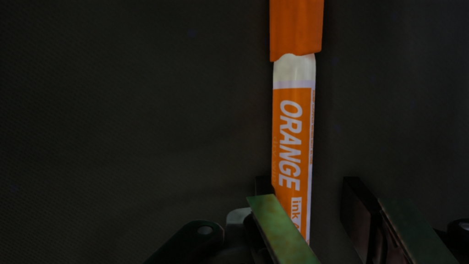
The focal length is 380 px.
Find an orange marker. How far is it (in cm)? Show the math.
Position in the image: (288, 190)
Endpoints: (272, 147), (312, 149)
Apparent size = sqrt((312 - 272)^2 + (149 - 147)^2) = 40 px
Physical size: about 1.6 cm
Distance = focal length * physical size / apparent size = 380 * 1.6 / 40 = 15.2 cm
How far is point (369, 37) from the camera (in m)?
0.144
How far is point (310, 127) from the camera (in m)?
0.143
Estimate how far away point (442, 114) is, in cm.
15.7
